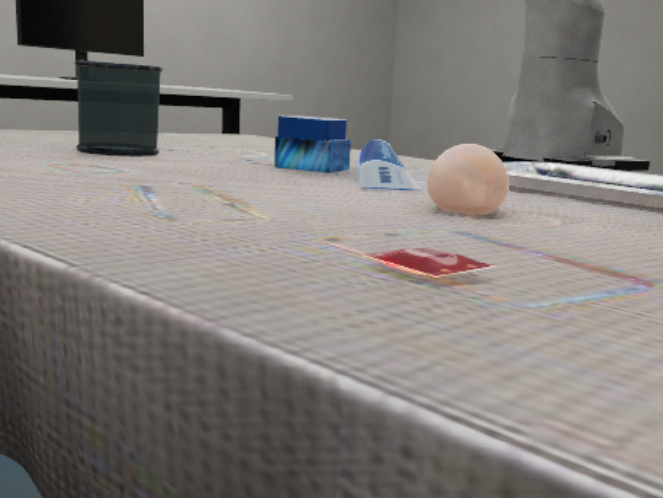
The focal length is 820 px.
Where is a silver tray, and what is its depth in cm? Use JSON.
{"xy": [656, 188], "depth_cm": 89.9}
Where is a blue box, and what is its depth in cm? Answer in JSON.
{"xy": [303, 148], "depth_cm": 83.9}
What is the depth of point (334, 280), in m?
0.373
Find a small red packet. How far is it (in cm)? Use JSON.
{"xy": [414, 259], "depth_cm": 39.1}
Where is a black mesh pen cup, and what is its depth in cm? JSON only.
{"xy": [110, 131], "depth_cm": 84.8}
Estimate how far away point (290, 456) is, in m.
0.274
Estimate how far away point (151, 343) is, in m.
0.321
